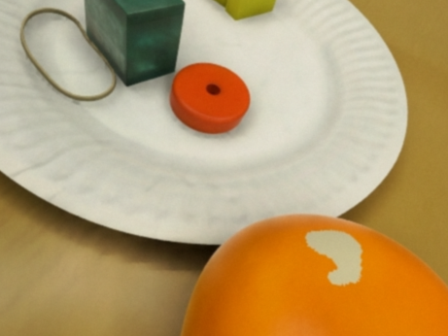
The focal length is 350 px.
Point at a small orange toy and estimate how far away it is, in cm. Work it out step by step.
Pixel: (191, 91)
Edge pixels: (173, 80), (243, 115)
Size in the image = √((243 − 173)² + (115 − 80)²) = 78 px
Real size ≈ 3.6 cm
Distance = focal length × real size ÷ size in the image = 350 × 3.6 ÷ 78 = 16.2 cm
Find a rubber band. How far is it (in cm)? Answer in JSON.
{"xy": [27, 50], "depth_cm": 15.3}
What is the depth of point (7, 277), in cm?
11.2
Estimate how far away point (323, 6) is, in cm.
22.3
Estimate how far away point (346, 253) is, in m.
0.08
